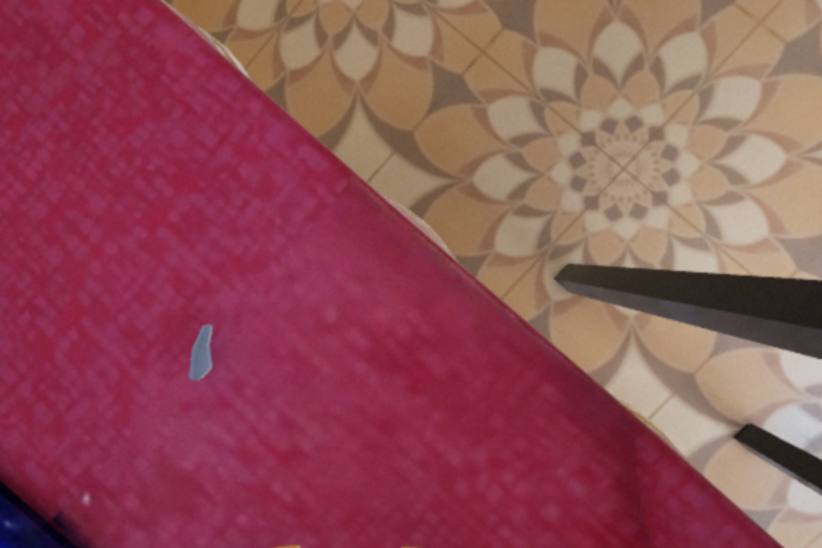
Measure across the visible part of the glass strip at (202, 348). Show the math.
True span: about 2.7 cm
Edge pixels: (199, 379), (205, 325)
Span in the image = sqrt((205 - 199)^2 + (379 - 325)^2) = 54 px
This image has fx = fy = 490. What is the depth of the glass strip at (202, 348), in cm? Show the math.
Distance = focal length * true span / span in the image = 490 * 2.7 / 54 = 24.5 cm
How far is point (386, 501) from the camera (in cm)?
23.6
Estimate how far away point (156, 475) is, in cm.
25.0
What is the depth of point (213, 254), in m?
0.24
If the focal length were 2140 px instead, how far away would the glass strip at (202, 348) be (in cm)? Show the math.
Distance = focal length * true span / span in the image = 2140 * 2.7 / 54 = 107.0 cm
